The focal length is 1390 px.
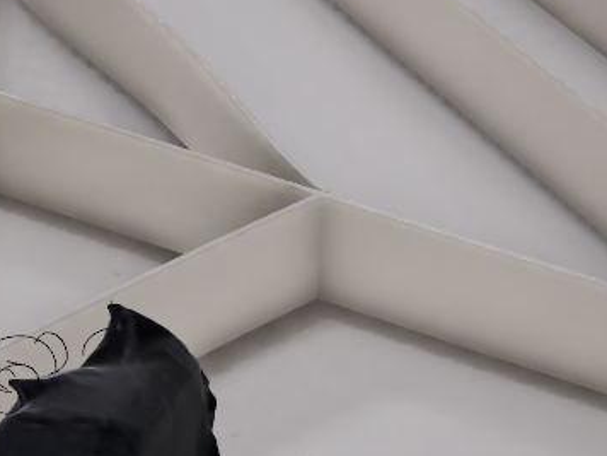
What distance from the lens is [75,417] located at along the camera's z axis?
0.281ft

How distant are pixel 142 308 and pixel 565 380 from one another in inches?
4.11

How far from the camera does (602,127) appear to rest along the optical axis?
35.2cm

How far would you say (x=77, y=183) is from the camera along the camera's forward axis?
36.0cm

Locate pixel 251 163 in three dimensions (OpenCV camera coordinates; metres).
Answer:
(-0.013, -0.016, 0.355)

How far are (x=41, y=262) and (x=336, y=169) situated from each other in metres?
0.084

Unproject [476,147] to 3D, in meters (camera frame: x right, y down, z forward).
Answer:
(0.049, -0.023, 0.394)

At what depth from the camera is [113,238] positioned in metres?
0.365

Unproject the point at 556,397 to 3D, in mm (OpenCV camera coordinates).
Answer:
(61, 41, 332)

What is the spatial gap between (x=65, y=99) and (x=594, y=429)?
178mm

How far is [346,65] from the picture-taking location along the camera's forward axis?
0.417m

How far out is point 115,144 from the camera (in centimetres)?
34.4

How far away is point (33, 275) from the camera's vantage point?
0.355 metres

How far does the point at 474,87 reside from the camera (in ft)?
1.290

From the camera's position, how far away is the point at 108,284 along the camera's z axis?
354 millimetres
